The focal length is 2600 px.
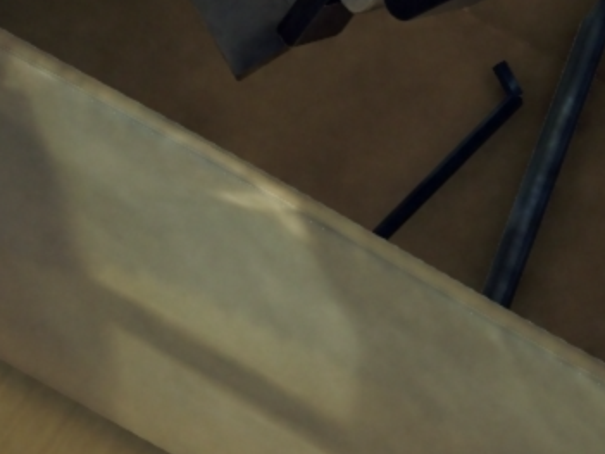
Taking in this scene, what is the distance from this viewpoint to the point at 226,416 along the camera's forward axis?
0.712m

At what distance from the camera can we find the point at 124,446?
2.565 feet

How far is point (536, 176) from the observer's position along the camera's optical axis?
0.793m

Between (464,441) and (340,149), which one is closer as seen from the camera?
(464,441)

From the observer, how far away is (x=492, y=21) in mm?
828

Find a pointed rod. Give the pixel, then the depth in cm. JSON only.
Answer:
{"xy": [569, 94], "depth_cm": 80.3}

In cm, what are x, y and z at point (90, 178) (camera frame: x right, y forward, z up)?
(-4.8, 59.3, 1.1)

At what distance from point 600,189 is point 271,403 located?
0.168 meters

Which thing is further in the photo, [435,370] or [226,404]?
[226,404]

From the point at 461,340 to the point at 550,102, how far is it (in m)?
0.276

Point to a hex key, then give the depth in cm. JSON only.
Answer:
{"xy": [445, 166], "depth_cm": 79.9}

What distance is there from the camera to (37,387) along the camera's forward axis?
78.9cm

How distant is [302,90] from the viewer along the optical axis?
0.815m

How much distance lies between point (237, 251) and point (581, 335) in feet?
0.739

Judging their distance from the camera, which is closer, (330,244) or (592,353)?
(330,244)

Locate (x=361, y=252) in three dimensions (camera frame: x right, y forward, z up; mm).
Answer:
(12, 532, -5)

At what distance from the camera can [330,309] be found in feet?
1.928

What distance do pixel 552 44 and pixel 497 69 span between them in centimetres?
2.6

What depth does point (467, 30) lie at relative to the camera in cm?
82.2
